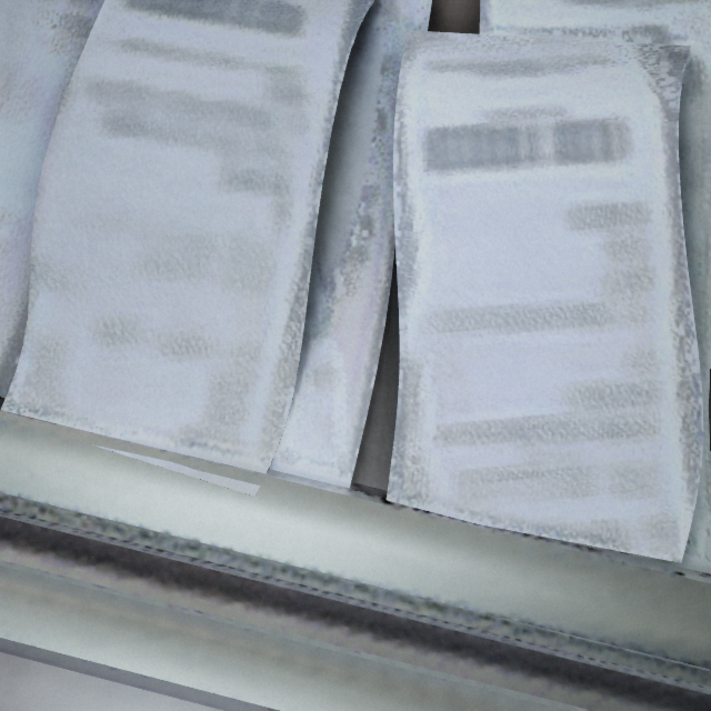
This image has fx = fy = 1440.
> What's the camera depth reading for the surface at (240, 134)? A rough figure will do. Reply in plain English.
Looks like 12 inches.
> how far away is the surface at (672, 710) from the camera in this shot
A rough figure will do. Reply in plain English.
11 inches, roughly.
> What distance is the white order ticket at pixel (134, 148) from the camera at? A rough figure will do. Reply in plain English.
Maybe 12 inches.
> What is the distance between the camera and the surface at (563, 432)? A rough figure will do. Reply in plain English.
12 inches or so.
> Along the viewing direction, how far away is the surface at (252, 117)? A rough figure will do. Reply in plain English.
It's roughly 12 inches from the lens.
> what is distance between the surface at (252, 117) and the surface at (563, 432)
A rough figure will do. Reply in plain English.
4 inches
> What is the depth value of the surface at (580, 283)? A rough figure will do. Reply in plain English.
About 12 inches.
